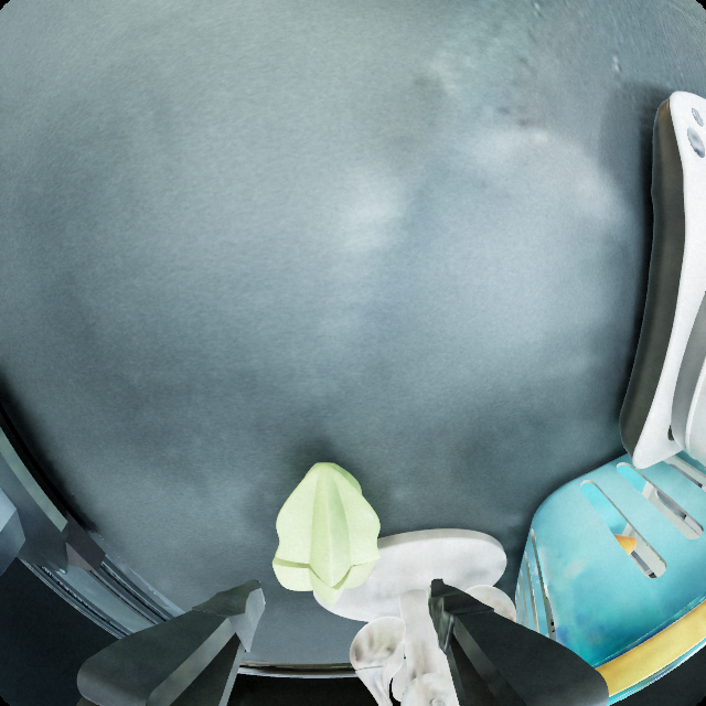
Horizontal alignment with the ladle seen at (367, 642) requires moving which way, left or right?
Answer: Right.
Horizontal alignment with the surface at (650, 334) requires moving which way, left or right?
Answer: Right.
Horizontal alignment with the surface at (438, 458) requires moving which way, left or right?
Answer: Right.
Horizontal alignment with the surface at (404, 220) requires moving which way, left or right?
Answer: Right.
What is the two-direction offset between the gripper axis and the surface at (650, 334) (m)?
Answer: Right: 0.130 meters, up: 0.099 meters.
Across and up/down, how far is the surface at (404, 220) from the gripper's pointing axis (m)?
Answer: Right: 0.020 meters, up: 0.136 meters.
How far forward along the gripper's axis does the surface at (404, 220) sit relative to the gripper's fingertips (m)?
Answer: Approximately 0.016 meters.
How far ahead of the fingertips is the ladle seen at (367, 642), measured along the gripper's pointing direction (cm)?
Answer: Approximately 1.8 centimeters.
